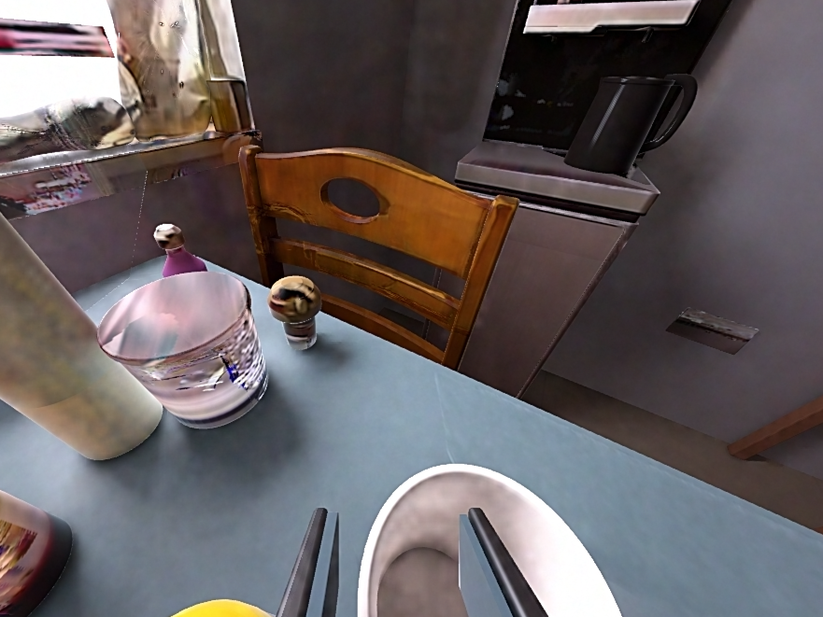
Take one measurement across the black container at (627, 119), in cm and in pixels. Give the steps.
Physical span ≈ 16.6 cm
Edge pixels: (592, 103), (669, 138)
Span in pixels = √((669 - 592)² + (138 - 103)²) = 85 px
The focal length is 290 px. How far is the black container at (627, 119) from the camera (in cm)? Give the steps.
Depth = focal length · physical span / span in pixels = 290 · 16.6 / 85 = 56.6 cm
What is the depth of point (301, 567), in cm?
6.1
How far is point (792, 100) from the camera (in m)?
0.580
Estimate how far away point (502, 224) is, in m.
0.290
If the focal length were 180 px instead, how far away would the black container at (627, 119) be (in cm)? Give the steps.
Depth = focal length · physical span / span in pixels = 180 · 16.6 / 85 = 35.2 cm
